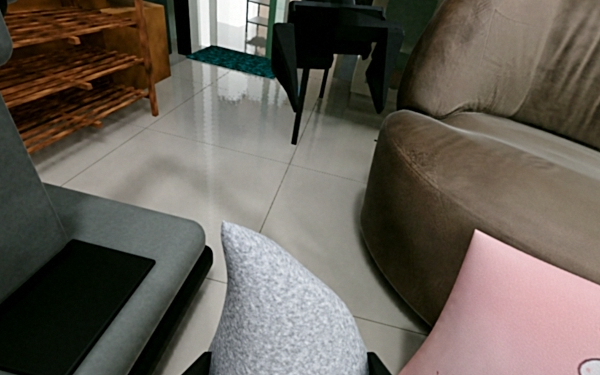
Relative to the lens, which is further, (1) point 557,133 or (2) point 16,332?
(1) point 557,133

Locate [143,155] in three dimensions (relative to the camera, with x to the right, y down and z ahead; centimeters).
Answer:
(-55.7, -10.9, 108.8)

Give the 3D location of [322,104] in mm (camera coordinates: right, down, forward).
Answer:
(133, -488, 1801)

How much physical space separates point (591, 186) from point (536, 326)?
283 millimetres

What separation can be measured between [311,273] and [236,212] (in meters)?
0.857

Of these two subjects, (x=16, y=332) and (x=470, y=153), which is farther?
(x=470, y=153)

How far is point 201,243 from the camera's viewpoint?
0.598 meters

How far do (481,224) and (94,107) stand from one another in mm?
1478

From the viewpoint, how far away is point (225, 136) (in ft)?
4.250

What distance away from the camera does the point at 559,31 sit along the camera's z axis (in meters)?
0.738

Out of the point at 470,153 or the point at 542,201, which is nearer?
the point at 542,201

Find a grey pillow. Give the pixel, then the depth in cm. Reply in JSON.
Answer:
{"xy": [285, 356], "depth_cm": 8.3}

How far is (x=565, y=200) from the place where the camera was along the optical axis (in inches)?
17.80

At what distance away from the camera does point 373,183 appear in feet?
2.524

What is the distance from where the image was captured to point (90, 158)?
1.027 m

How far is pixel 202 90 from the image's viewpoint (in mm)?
1660

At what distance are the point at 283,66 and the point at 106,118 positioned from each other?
1.200m

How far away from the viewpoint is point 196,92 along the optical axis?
1617 millimetres
